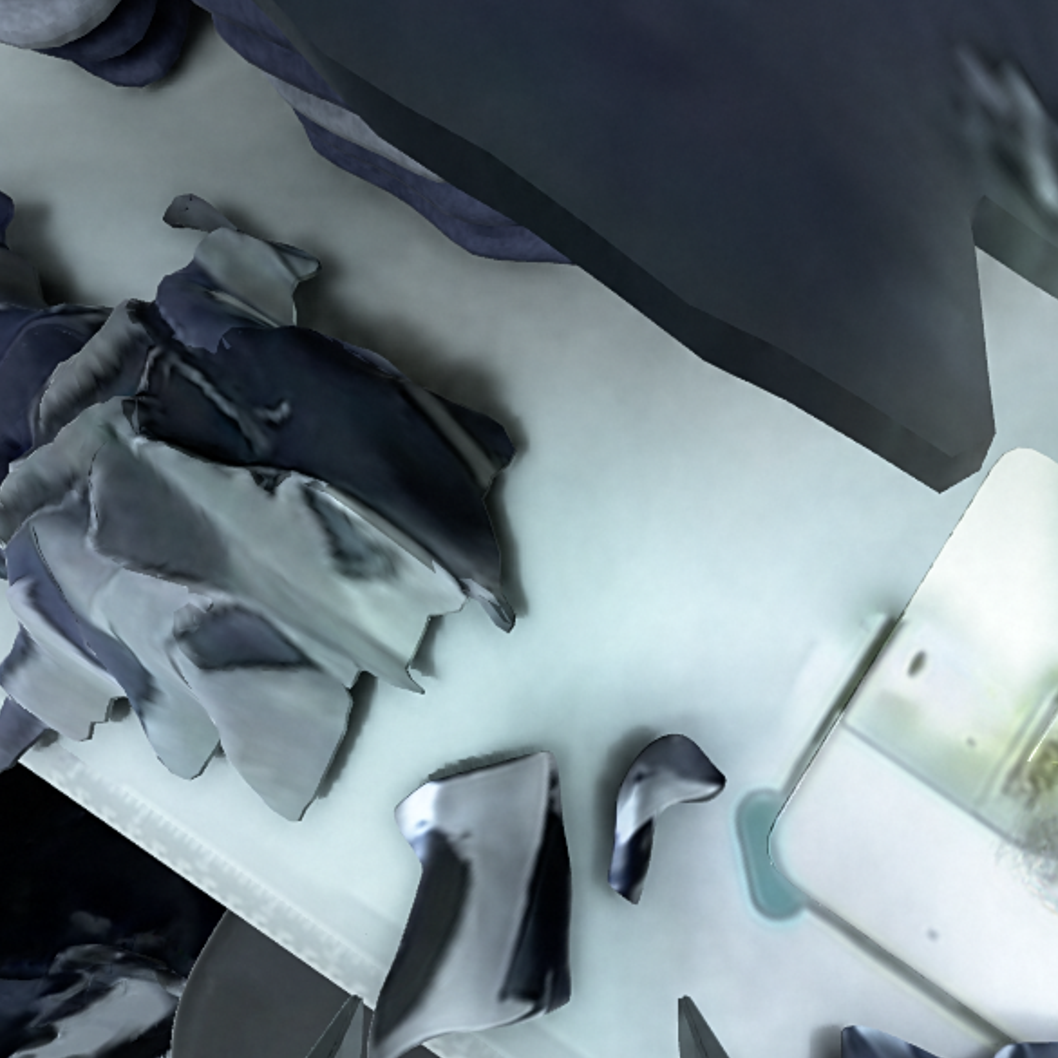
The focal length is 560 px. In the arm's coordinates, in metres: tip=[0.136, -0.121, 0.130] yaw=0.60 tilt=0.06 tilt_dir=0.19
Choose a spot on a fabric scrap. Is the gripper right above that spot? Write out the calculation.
Fabric scrap: pixel (483, 850)
Going straight down, the gripper lands at: (517, 927)
Error right in the image ~ -0.010 m
Error up in the image ~ 0.017 m
Image right, in the arm's axes = (cos(yaw), sin(yaw)) = (cos(0.60), sin(0.60)) = (0.825, 0.565)
Image up, in the arm's axes = (-sin(yaw), cos(yaw)) = (-0.565, 0.825)
Move = error right * image right + error up * image up = -0.010 * (0.825, 0.565) + 0.017 * (-0.565, 0.825) = (-0.018, 0.008) m
Goal = tip + move = (0.136, -0.121) + (-0.018, 0.008) = (0.118, -0.113) m
Length of the move = sqrt((-0.018)**2 + 0.008**2) = 0.01970 m
Lined up (within 0.02 m)? 0.01970 < 0.02, so yes
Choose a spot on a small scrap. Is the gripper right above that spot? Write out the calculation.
Small scrap: pixel (677, 771)
Going straight down, the gripper lands at: (517, 927)
Error right in the image ~ 0.048 m
Error up in the image ~ 0.044 m
Image right, in the arm's axes = (cos(yaw), sin(yaw)) = (cos(0.60), sin(0.60)) = (0.825, 0.565)
Image up, in the arm's axes = (-sin(yaw), cos(yaw)) = (-0.565, 0.825)
Move = error right * image right + error up * image up = 0.048 * (0.825, 0.565) + 0.044 * (-0.565, 0.825) = (0.015, 0.063) m
Goal = tip + move = (0.136, -0.121) + (0.015, 0.063) = (0.151, -0.058) m
Length of the move = sqrt(0.015**2 + 0.063**2) = 0.065 m
Lined up (within 0.02 m)? 0.065 >= 0.02, so no
